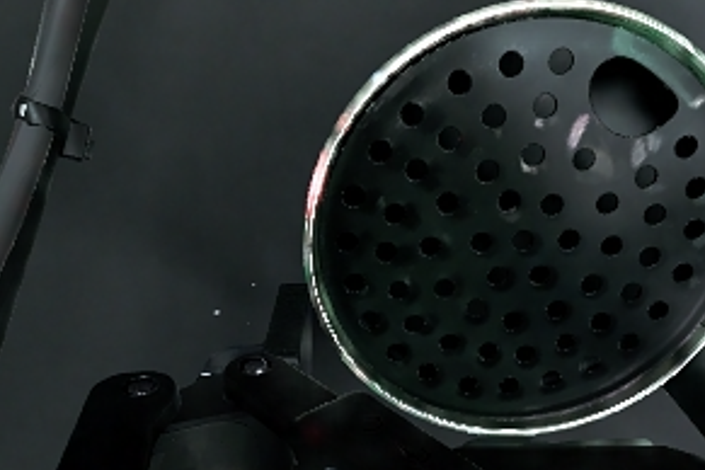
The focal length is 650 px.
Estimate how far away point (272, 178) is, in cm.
15.7
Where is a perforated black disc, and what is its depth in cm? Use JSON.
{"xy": [456, 255], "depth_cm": 13.0}
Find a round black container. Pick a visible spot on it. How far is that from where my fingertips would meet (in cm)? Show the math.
Where the fingertips would meet: at (472, 298), depth ≈ 17.3 cm
Round black container: at (376, 86), depth ≈ 11.2 cm
Forward = object depth - fingertip depth = 11.2 - 17.3 = -6.1 cm
Right of the fingertips ≈ -2.7 cm
Down from the fingertips ≈ -3.7 cm
Total distance = sqrt(forward^2 + right^2 + down^2) = sqrt((-6.1)^2 + (-2.7)^2 + (-3.7)^2) = 7.6 cm
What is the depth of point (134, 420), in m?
0.099
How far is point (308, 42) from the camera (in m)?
0.144
